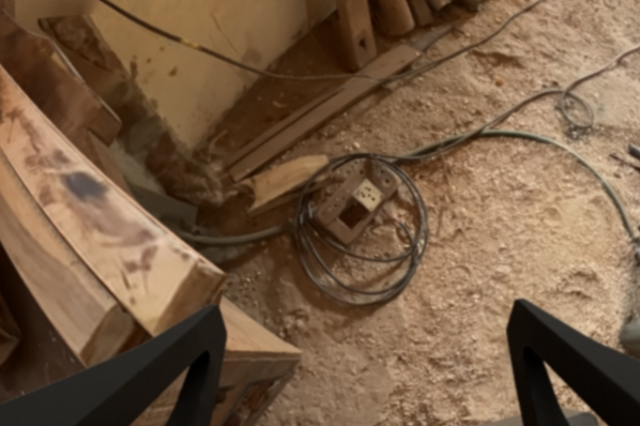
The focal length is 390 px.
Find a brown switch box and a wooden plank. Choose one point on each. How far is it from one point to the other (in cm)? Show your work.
Brown switch box: at (345, 214), depth ≈ 119.8 cm
Wooden plank: at (265, 151), depth ≈ 126.9 cm
Gap in the image plane ≈ 34.2 cm
Depth gap = 126.9 - 119.8 = 7.1 cm
Straight-line distance = √(gap in the image plane² + depth gap²) = √(34.2² + 7.1²) = 34.9 cm
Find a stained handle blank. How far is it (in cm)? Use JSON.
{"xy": [142, 265], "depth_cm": 18.2}
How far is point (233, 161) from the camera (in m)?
1.254
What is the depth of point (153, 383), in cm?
6.7
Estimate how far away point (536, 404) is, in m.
0.085
